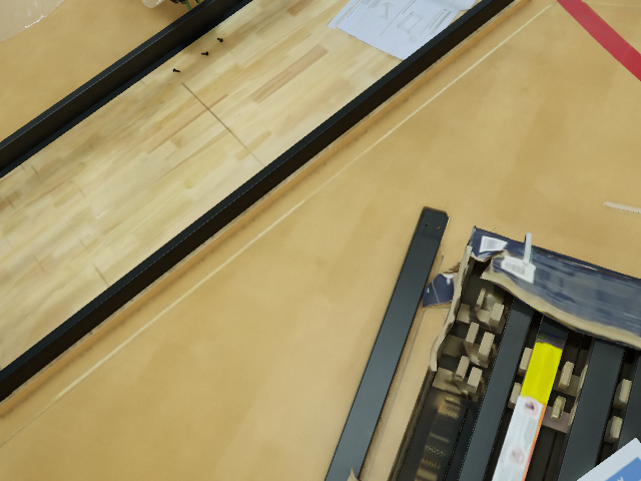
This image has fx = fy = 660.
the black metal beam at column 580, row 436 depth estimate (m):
1.1
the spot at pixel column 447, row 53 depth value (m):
1.7
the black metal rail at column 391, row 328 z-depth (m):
1.4
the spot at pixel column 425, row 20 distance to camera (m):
1.7
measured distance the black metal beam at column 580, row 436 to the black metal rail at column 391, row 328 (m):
0.4
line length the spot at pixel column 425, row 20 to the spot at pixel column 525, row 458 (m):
1.1
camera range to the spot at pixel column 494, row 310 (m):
1.3
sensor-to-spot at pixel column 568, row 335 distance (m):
1.3
